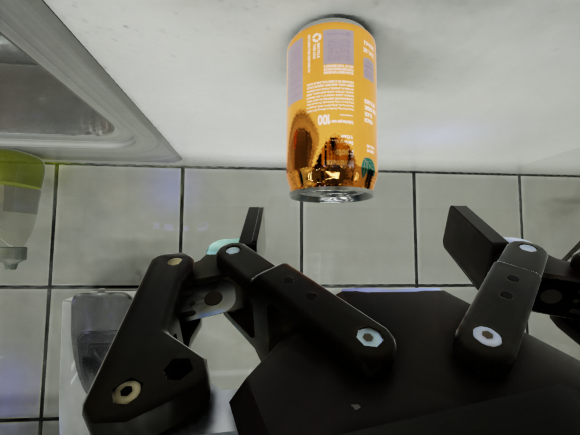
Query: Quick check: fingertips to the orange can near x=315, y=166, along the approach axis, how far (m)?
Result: 0.029
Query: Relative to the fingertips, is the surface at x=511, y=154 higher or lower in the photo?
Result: higher
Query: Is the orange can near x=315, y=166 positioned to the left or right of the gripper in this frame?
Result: left
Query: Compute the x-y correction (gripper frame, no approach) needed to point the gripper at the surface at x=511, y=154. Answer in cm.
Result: 29.0 to the right, 5.9 down
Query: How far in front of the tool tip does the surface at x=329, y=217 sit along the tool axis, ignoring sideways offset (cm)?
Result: 37.5
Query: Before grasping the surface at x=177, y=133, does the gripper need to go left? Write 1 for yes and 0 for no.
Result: 1
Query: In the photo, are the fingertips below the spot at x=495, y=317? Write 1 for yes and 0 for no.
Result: 0
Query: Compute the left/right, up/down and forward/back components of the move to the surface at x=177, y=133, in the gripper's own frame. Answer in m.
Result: 0.170 to the left, 0.014 down, 0.259 forward
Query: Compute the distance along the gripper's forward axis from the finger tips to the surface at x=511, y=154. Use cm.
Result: 33.4
